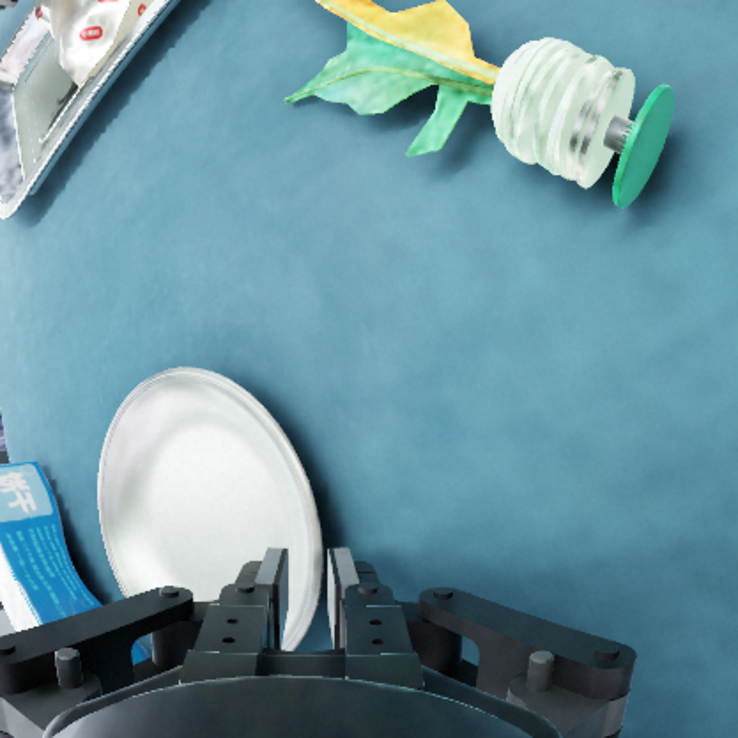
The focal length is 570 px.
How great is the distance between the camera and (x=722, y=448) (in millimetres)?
144

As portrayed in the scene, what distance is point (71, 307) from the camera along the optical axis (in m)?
0.301

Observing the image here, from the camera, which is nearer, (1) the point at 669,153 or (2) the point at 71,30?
(1) the point at 669,153

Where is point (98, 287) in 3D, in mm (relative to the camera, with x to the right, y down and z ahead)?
(-149, -43, 287)

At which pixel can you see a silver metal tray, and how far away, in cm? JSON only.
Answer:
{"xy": [15, 99], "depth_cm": 36.5}

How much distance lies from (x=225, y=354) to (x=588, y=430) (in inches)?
5.84

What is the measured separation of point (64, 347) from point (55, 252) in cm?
6.3

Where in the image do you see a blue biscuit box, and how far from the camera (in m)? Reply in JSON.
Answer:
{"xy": [0, 535], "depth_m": 0.260}

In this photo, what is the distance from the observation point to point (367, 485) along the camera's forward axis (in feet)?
0.664

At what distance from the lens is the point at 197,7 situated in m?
0.254

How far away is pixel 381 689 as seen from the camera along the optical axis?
5.2 cm

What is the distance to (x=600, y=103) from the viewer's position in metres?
0.125

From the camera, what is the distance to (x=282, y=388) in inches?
8.72

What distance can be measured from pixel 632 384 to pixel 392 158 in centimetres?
11.4

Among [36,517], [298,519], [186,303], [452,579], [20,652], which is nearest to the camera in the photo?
[20,652]

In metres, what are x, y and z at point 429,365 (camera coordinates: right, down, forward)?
(0.020, -0.001, 0.191)

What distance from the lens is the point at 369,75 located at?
19.0cm

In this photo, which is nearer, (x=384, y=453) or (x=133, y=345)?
(x=384, y=453)

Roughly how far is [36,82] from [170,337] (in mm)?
271
